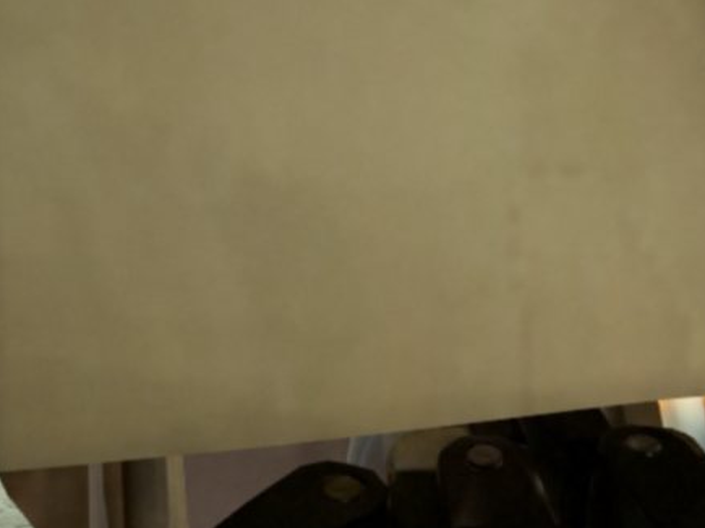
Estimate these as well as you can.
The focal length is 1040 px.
Measured in 3D, the distance from pixel x=357, y=310 to pixel x=89, y=334 is 2 centimetres.
Looking through the camera, pixel x=140, y=515 is about 14 centimetres away.
From the lens, pixel x=89, y=334 is about 7 centimetres away.
Pixel x=357, y=310 appears at a camera distance of 8 centimetres.
Seen from the camera, pixel x=263, y=141 lies at a depth of 8 centimetres.
The distance from the camera to pixel x=174, y=81 is 8 centimetres.
Looking through the camera, pixel x=122, y=229 is about 8 centimetres away.
Pixel x=12, y=290 has a depth from the camera of 7 centimetres.
